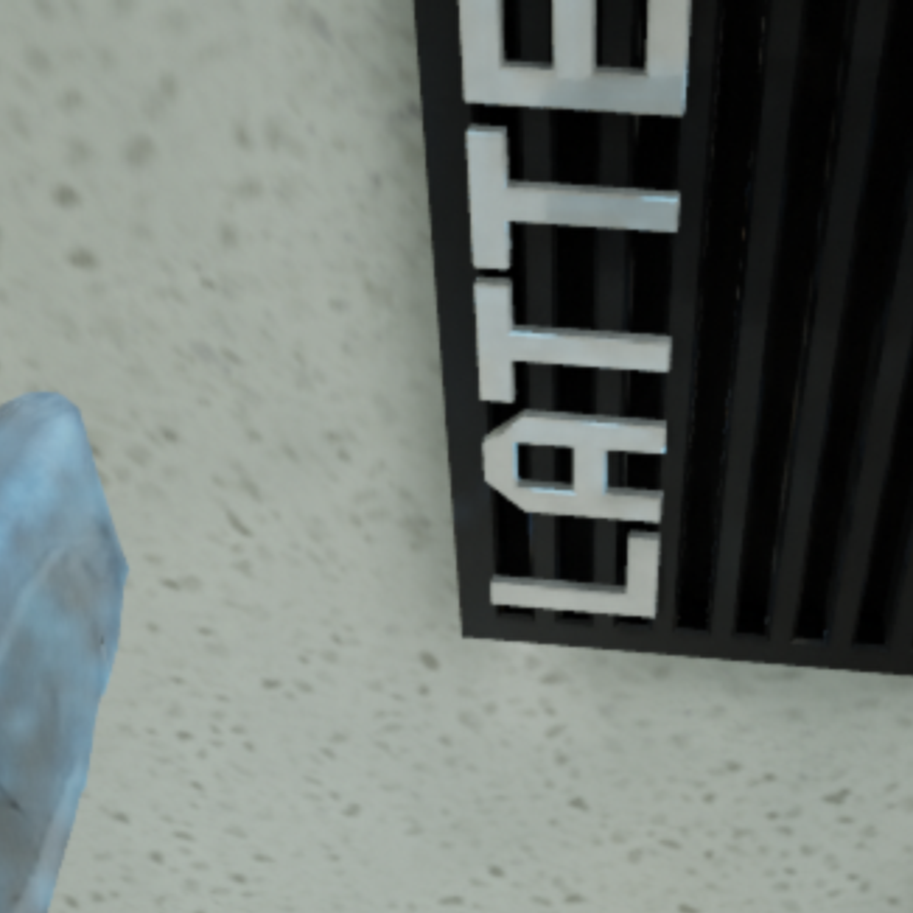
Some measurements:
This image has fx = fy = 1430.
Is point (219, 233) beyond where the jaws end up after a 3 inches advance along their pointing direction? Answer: no
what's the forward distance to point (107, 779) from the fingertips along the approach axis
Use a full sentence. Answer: Projected onto the approach axis, the distance from the fingertips to point (107, 779) comes to 2.8 inches.
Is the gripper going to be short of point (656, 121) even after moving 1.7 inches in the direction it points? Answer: yes
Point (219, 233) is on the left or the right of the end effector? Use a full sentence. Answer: With respect to the fingers, point (219, 233) is located on the left.
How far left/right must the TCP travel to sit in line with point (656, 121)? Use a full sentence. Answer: I need to move sideways to line up with point (656, 121), and the move is 0.3 inches left.
